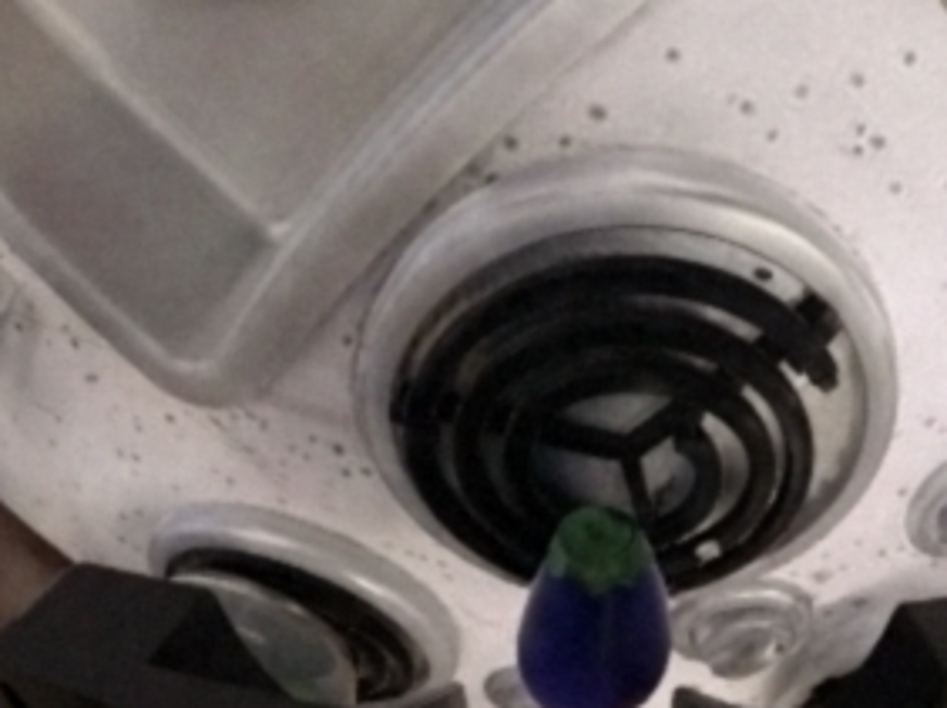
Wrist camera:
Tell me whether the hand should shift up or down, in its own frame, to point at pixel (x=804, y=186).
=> up
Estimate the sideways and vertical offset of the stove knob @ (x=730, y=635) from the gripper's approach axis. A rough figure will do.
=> right 5 cm / down 2 cm
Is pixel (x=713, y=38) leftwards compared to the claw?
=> no
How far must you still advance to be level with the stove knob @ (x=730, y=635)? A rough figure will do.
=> 5 cm
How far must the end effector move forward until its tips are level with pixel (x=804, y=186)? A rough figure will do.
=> 2 cm
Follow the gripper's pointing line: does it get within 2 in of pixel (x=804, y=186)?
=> no
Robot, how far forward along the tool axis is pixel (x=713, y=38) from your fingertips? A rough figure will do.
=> 1 cm
